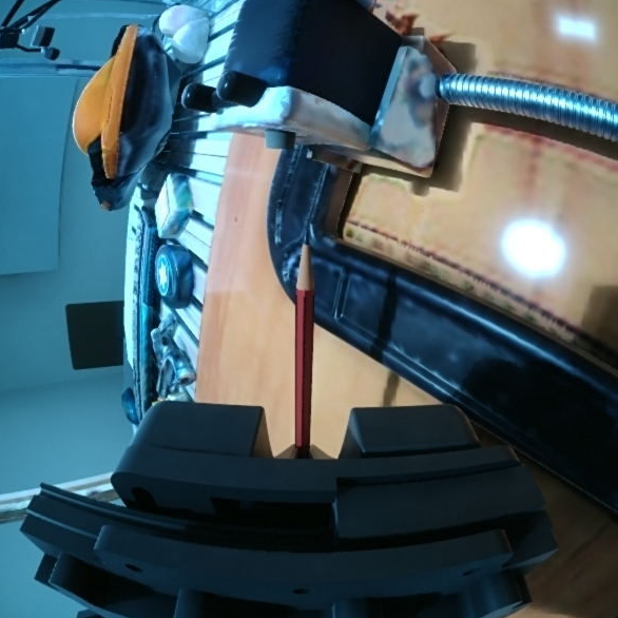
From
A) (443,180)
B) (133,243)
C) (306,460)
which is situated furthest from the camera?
(133,243)

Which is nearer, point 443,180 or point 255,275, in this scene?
point 443,180

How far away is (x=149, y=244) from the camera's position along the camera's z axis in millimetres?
399

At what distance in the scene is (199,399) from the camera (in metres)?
0.358

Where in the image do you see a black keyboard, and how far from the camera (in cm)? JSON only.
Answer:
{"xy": [141, 250], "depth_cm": 42.7}

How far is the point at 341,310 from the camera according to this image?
16.1cm

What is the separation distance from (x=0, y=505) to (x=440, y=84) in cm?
59.1

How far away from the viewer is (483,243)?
12.1 cm

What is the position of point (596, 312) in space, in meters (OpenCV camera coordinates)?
(0.105, 0.001, 0.088)

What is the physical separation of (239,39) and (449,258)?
4.83 inches

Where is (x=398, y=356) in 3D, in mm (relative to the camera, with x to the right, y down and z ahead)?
(38, 21, 137)

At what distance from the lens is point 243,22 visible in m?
0.088

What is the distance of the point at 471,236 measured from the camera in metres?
0.124

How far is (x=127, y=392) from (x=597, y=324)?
0.852 m

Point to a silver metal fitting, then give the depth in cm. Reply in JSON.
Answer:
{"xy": [162, 346], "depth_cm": 40.2}

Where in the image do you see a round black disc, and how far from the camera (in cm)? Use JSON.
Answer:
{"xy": [180, 269], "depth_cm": 33.3}

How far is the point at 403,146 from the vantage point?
10.6 centimetres

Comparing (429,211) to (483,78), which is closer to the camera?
(483,78)

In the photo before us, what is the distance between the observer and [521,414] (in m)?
0.098

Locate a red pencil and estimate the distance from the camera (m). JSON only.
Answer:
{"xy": [303, 423], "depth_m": 0.130}

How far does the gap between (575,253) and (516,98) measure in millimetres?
59
